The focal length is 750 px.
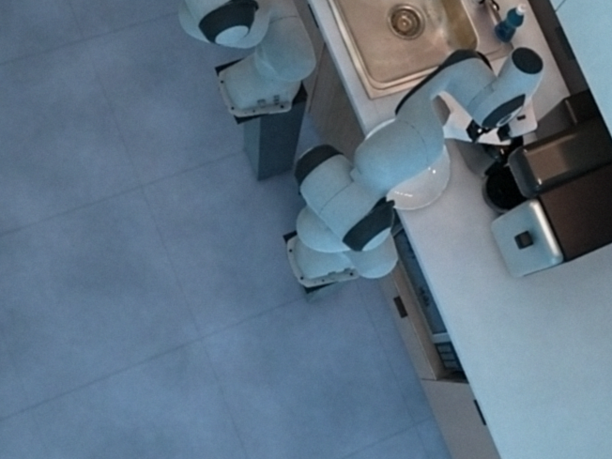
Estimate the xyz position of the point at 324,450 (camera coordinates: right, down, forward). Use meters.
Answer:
(0.070, 0.805, 2.763)

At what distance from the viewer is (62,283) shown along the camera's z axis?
2.805m

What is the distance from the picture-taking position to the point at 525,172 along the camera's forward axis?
178.4 centimetres

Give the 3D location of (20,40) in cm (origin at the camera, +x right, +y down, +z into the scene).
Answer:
(-104.5, -69.9, 294.7)

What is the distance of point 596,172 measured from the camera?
178.5 cm

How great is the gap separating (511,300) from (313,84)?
40.48 inches

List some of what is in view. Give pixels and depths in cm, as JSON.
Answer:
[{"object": "boxy black appliance", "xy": [558, 224], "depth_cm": 175.4}, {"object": "wooden drawer", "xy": [420, 366], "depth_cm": 263.4}]

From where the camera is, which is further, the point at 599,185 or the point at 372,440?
the point at 372,440

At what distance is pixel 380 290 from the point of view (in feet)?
9.443

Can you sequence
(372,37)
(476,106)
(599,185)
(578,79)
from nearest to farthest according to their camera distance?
(476,106) < (599,185) < (578,79) < (372,37)

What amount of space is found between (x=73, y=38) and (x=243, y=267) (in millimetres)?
1073

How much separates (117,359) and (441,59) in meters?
1.537

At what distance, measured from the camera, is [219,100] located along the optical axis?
9.719 feet

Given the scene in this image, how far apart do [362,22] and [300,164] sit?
1.048m

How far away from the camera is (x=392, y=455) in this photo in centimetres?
277.5

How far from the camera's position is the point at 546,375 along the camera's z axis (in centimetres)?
200.2

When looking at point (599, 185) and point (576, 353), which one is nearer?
point (599, 185)

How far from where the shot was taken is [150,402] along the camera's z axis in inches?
108.42
